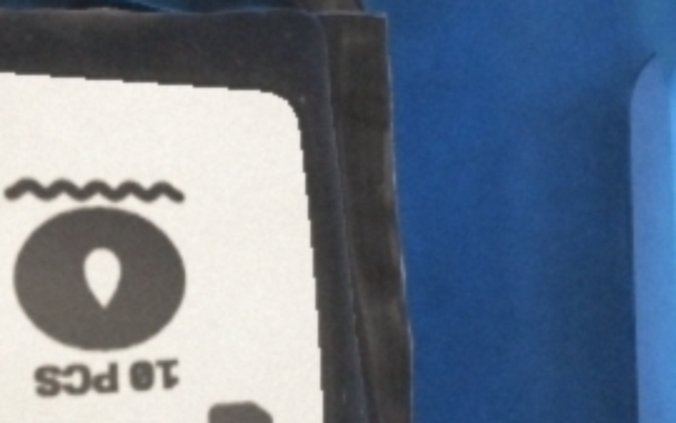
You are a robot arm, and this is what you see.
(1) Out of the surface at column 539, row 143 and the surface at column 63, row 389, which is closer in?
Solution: The surface at column 63, row 389
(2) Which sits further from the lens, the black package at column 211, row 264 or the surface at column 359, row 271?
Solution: The surface at column 359, row 271
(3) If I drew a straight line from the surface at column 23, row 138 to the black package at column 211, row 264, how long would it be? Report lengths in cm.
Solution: 3.0cm
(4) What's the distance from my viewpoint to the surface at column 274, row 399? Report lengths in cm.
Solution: 18.5cm
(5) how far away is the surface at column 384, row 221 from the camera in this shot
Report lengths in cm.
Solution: 21.5cm
